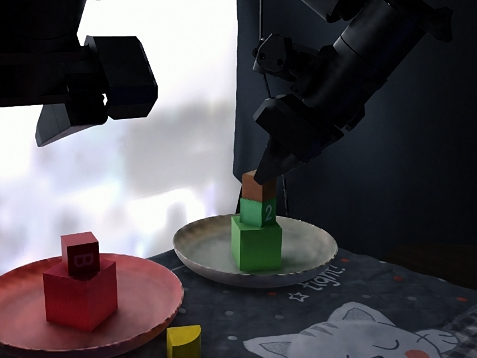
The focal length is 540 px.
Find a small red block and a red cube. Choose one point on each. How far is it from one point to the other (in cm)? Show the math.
Small red block: at (78, 258), depth: about 49.5 cm
Red cube: at (84, 305), depth: about 49.2 cm
Gap across the image: about 4.3 cm
Depth gap = 49.5 - 49.2 = 0.3 cm
Total distance = sqrt(gap across the image^2 + depth gap^2) = sqrt(4.3^2 + 0.3^2) = 4.3 cm
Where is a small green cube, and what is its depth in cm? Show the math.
Position in the image: (254, 212)
Edges: (239, 211), (275, 212)
Size in pixels = sqrt((275 - 239)^2 + (212 - 211)^2) = 36 px
True size: about 4.2 cm
Distance from the camera = focal length * true size / size in pixels = 540 * 4.2 / 36 = 63.0 cm
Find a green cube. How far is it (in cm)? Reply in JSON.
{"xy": [262, 242], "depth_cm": 61.9}
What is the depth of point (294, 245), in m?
0.698
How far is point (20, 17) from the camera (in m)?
0.273
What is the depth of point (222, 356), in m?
0.461
